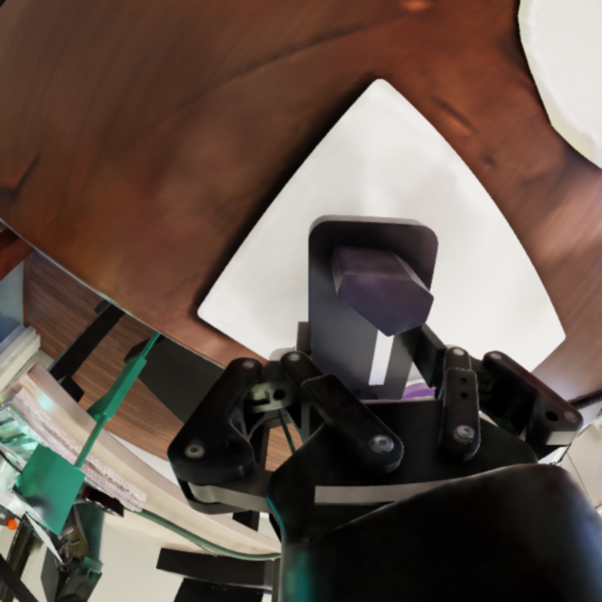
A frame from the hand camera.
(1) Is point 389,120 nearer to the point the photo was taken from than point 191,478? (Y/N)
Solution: N.
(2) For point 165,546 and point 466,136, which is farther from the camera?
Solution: Point 165,546.
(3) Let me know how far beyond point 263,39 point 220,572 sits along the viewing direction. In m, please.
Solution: 0.448 m.
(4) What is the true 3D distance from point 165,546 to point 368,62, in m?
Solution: 1.195 m.
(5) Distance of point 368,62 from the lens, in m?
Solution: 0.128 m.
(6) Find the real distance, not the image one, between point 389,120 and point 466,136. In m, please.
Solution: 0.055 m.
